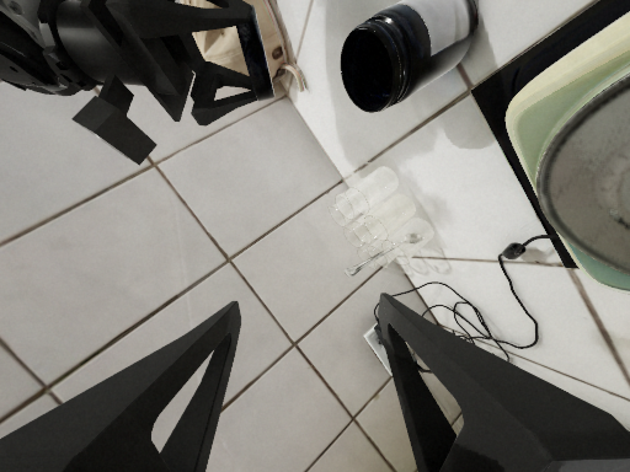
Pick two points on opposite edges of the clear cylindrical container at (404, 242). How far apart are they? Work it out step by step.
Physical size ≈ 8.1 cm
Opposite edges: (390, 258), (426, 221)
Apparent size = √((426 - 390)² + (258 - 221)²) = 52 px
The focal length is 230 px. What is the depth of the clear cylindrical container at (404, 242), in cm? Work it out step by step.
Distance from the camera = focal length · physical size / apparent size = 230 · 8.1 / 52 = 35.8 cm
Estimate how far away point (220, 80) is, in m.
0.247
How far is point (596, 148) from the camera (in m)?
0.124
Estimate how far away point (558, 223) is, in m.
0.159
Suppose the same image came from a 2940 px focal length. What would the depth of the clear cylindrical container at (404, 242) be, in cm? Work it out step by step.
Distance from the camera = focal length · physical size / apparent size = 2940 · 8.1 / 52 = 458.0 cm
